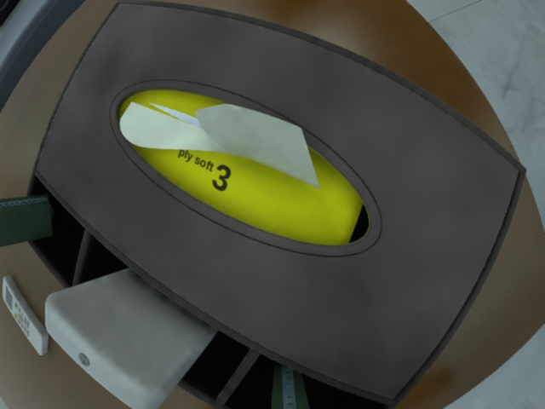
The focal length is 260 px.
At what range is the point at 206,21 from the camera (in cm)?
9.0

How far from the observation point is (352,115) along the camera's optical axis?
82 mm

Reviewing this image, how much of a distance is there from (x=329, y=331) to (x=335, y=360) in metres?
0.014

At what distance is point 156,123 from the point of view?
93mm

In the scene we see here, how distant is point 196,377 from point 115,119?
0.415ft

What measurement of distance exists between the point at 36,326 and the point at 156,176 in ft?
1.194

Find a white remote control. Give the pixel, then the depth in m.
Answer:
(36, 331), 0.218 m

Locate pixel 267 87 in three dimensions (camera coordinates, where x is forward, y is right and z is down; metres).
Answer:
(0.086, -0.002, -0.042)

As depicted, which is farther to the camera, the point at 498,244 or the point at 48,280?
the point at 48,280

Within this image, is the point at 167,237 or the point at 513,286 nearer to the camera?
the point at 167,237

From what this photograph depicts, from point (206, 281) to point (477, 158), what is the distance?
4.46 inches

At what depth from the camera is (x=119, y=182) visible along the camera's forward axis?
9.6cm

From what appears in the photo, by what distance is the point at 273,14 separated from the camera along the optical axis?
0.185 metres

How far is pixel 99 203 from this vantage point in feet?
0.320

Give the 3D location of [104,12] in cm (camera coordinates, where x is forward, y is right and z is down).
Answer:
(21.7, -22.1, -25.3)

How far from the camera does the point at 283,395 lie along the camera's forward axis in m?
0.086

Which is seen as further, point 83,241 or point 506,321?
point 506,321

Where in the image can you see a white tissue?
(220, 133)

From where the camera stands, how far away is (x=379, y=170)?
0.081m
